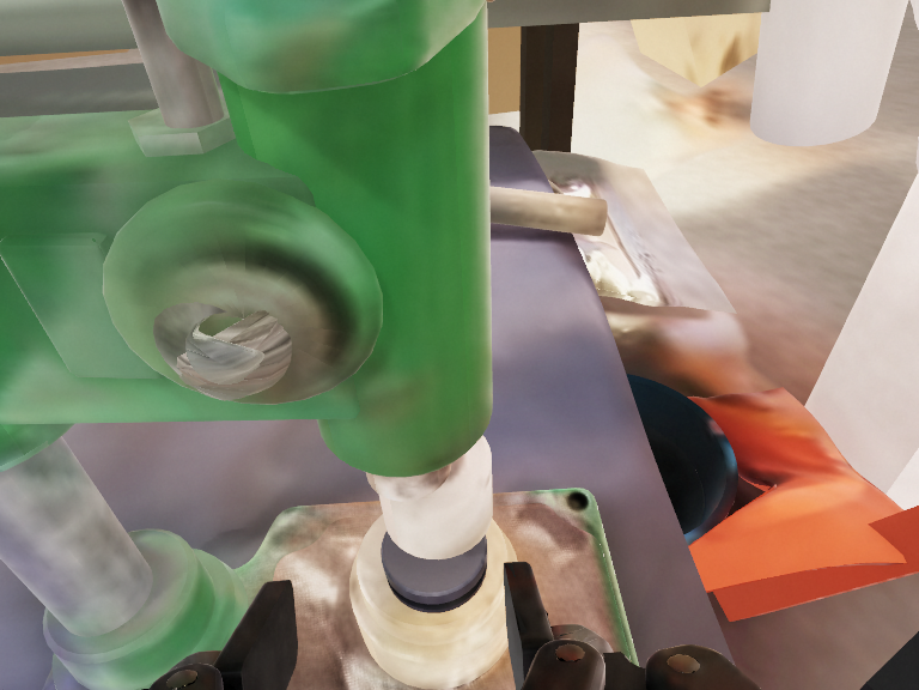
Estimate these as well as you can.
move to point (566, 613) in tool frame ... right 5.6 cm / down 3.9 cm / forward 6.4 cm
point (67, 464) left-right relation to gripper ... left
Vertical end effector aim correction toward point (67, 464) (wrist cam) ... up
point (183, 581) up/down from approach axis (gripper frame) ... down 1.9 cm
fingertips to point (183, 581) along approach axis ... 5.3 cm
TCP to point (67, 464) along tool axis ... 1.5 cm
